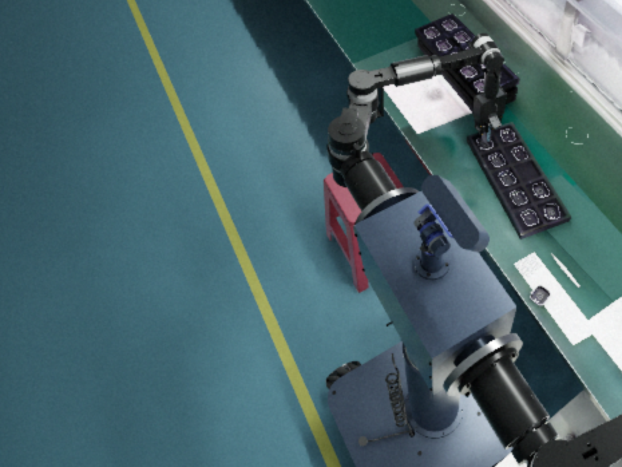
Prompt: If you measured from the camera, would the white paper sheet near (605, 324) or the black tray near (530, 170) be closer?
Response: The white paper sheet is the nearer one.

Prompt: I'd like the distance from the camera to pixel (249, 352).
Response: Pixel (249, 352) sits about 8.2 feet away.

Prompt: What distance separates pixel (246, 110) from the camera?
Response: About 10.3 feet.

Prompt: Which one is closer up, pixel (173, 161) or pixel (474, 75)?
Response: Pixel (474, 75) is nearer the lens.

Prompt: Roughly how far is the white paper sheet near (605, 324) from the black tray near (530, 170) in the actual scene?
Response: About 1.7 feet apart.

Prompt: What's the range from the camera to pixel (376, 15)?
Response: 7.5 feet or so.

